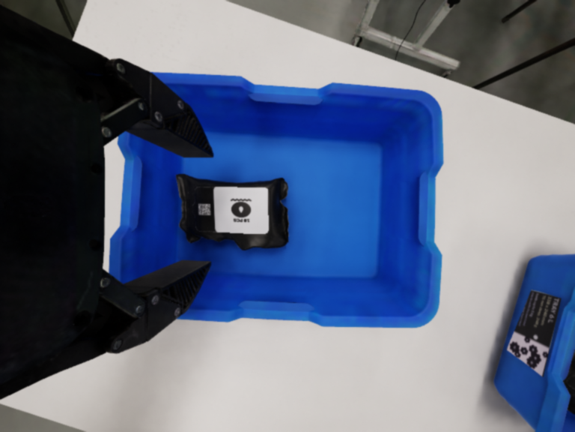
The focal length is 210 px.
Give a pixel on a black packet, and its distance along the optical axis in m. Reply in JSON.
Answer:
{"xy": [248, 213], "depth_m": 0.242}

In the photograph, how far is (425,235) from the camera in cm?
21.5

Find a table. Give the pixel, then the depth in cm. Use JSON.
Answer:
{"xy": [364, 31], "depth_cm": 97.3}

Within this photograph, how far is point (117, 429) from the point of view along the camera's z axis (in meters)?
0.266

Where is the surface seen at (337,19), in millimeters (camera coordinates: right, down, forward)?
(258, -1020, 1080)

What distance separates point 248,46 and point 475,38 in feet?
4.918

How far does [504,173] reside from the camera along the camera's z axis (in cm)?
29.3

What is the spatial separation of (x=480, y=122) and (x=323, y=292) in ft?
1.061

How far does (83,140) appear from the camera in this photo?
2.39 inches

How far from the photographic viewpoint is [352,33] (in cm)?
108.1

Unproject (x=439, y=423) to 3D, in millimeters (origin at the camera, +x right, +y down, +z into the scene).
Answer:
(205, 279, 280)

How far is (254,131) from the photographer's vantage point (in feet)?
0.892

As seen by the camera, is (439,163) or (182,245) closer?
(439,163)

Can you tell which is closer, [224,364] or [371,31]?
[224,364]

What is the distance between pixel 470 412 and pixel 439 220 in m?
0.263

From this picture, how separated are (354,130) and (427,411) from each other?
38.4 cm

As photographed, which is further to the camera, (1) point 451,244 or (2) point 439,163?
(1) point 451,244

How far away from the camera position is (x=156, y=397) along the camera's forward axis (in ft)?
0.882

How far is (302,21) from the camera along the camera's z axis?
1075 mm
